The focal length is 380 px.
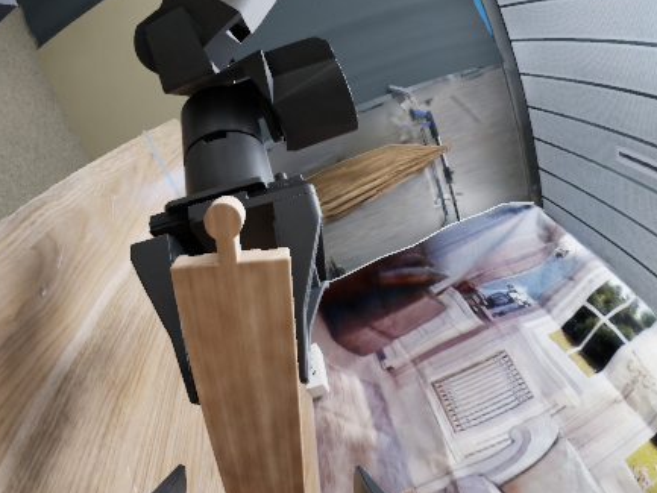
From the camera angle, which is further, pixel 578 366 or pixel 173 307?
pixel 578 366

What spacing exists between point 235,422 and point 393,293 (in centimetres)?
103.8

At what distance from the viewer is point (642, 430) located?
486 mm

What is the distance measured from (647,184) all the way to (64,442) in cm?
192.6

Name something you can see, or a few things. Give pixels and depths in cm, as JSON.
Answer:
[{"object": "flat wooden board", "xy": [245, 384], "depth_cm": 12.9}]

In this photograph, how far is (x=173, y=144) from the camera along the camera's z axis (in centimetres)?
63.9

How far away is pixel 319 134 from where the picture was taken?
24.7 centimetres

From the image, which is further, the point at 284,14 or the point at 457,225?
the point at 284,14

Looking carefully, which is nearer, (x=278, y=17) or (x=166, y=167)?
(x=166, y=167)

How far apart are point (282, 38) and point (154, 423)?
1.79 m

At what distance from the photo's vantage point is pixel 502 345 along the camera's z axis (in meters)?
0.81

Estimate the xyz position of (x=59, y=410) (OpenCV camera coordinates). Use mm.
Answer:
(-185, 116, 200)

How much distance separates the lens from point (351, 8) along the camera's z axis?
1.63 meters

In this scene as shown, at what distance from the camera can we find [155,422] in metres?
0.30

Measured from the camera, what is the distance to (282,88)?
0.23 meters

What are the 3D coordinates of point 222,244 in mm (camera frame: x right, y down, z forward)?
(-32, -1, 112)

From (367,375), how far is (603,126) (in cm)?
155.1

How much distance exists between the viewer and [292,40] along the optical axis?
1.65m
